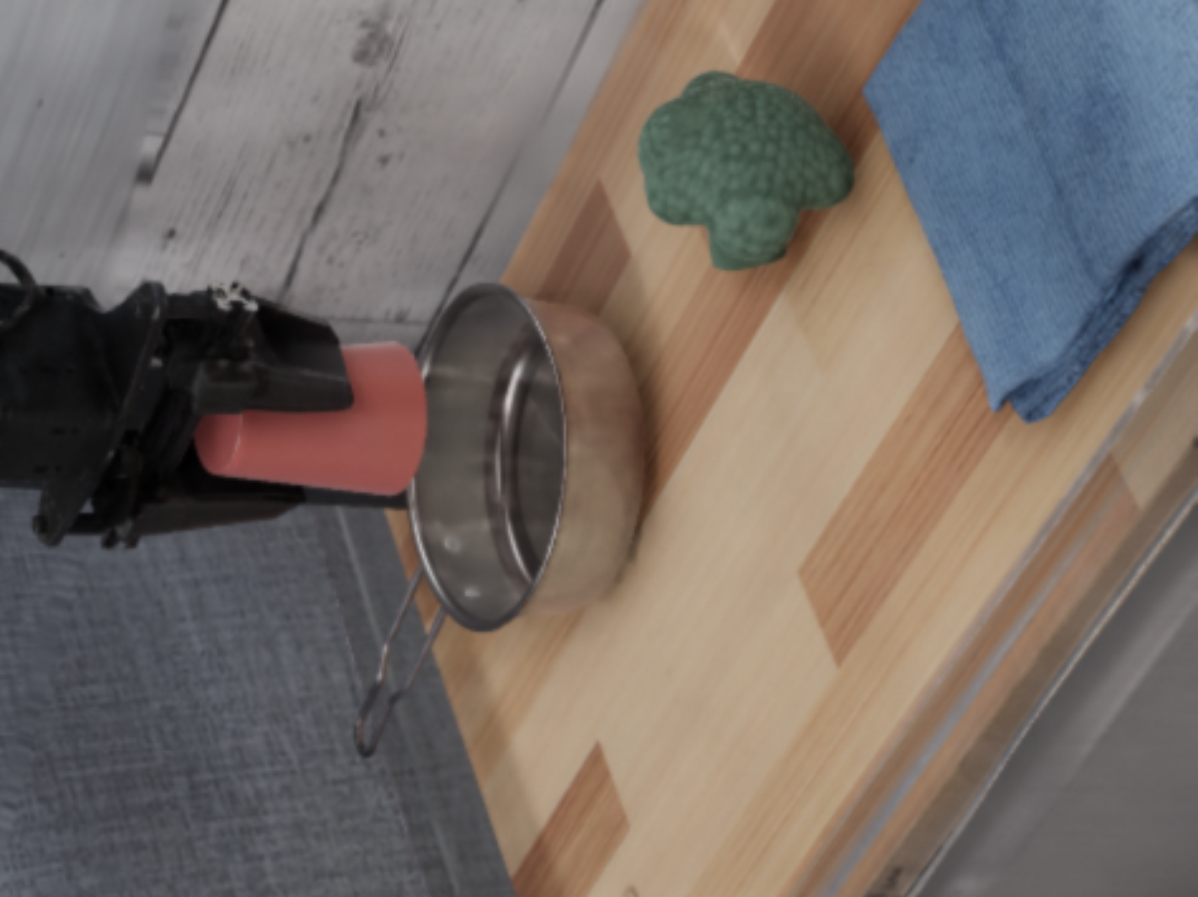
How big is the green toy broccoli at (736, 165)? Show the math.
Real size: about 4.6 cm
Opposite edges: (673, 224), (808, 101)
Apparent size = sqrt((808 - 673)^2 + (224 - 101)^2) = 183 px
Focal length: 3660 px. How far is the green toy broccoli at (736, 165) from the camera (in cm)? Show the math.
Depth = focal length * real size / apparent size = 3660 * 4.6 / 183 = 92.0 cm
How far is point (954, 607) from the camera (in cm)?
84.9
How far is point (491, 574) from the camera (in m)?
1.036
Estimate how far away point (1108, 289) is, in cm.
79.0
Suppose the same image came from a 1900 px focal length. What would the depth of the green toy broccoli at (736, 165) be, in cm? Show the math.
Depth = focal length * real size / apparent size = 1900 * 4.6 / 183 = 47.8 cm
